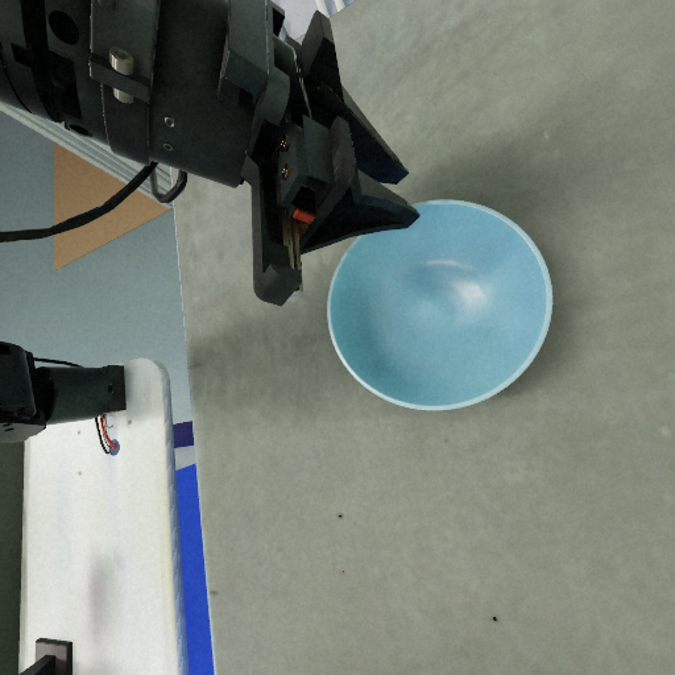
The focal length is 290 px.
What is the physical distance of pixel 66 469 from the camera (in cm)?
37.2

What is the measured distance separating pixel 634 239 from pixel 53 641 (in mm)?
689

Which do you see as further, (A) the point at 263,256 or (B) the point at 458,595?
(B) the point at 458,595

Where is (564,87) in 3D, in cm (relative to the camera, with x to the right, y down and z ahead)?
(17.0, -18.7, 21.6)

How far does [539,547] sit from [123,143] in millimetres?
307

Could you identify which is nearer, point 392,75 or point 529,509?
point 529,509

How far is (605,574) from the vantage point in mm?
179

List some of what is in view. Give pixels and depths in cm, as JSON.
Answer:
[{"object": "blue bowl", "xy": [433, 277], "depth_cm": 23.1}]

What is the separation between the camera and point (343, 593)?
0.770ft

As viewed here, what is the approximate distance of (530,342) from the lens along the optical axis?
0.542 ft

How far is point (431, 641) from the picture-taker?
0.209 meters

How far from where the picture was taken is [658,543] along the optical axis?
0.172 meters

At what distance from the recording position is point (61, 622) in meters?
0.343

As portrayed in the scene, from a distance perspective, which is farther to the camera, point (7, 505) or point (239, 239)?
point (7, 505)

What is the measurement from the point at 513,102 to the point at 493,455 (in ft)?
0.893

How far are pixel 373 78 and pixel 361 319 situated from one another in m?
0.237

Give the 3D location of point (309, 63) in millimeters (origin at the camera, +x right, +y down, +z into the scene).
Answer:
(-13, -124, 132)

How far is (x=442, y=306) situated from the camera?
0.748ft
